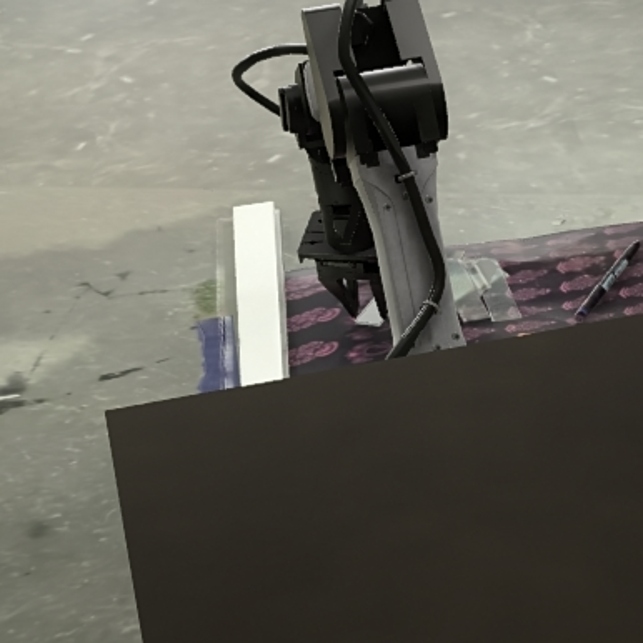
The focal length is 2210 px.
> The long white bar @ column 252, row 299 is how far from the camera in feet? Roughly is fine. Write numbers in words.
seven feet
> The spot at pixel column 400, row 274 and the spot at pixel column 333, row 189: distance in feet? Roughly is fine. Write numbers in words.
one foot
> Where along the depth axis is the clear glass strip @ column 502, row 302, counting from the camera in feet? Roughly is fine. Write numbers in words.
seven feet
> I'd like the distance from the camera to the spot at pixel column 365, row 250. Use feet. Roughly is fine. Write numbers in words.
seven feet
> I'd like the distance from the camera to the spot at pixel column 299, row 105. Use feet. Roughly is fine. Write numbers in words.
six feet
